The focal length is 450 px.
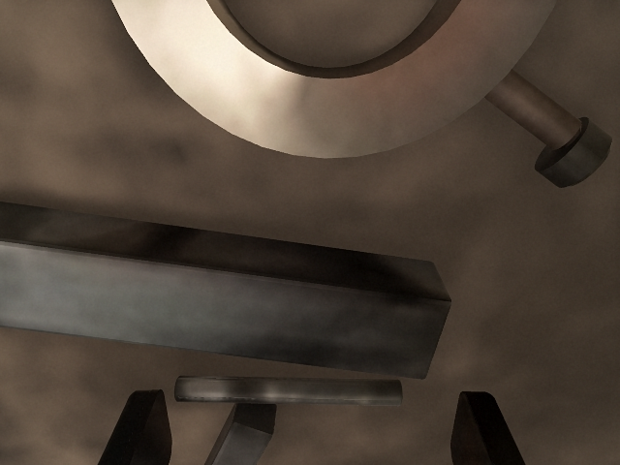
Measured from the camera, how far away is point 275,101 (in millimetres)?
70

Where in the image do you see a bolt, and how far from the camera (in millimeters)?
(573, 145), 77 millimeters

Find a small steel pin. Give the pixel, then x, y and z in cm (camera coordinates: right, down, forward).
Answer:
[315,395], at (0.1, 4.0, 11.0)

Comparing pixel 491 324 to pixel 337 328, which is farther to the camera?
pixel 491 324

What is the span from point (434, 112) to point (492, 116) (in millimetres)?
24

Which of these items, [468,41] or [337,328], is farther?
[337,328]

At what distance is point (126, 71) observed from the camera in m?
0.085

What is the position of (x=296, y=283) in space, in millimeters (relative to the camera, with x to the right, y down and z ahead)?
(-2, 9, 84)

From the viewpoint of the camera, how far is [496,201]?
9.5 cm

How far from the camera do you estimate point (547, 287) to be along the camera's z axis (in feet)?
0.342

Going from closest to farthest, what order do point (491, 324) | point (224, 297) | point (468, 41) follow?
point (468, 41) → point (224, 297) → point (491, 324)

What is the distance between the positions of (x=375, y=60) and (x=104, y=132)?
0.179 feet

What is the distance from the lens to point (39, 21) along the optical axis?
0.082 meters

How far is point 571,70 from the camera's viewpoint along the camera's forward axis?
84 millimetres

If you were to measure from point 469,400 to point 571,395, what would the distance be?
4.0 cm

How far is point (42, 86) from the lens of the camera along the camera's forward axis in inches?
3.41

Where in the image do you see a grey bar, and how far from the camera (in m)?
(260, 318), 0.088 m

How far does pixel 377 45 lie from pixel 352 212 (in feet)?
0.109

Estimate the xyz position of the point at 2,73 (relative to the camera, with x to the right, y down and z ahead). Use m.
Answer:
(-0.058, -0.030, 0.086)

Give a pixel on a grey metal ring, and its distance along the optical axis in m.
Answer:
(474, 29), 0.065 m

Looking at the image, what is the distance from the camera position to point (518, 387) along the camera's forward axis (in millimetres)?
118
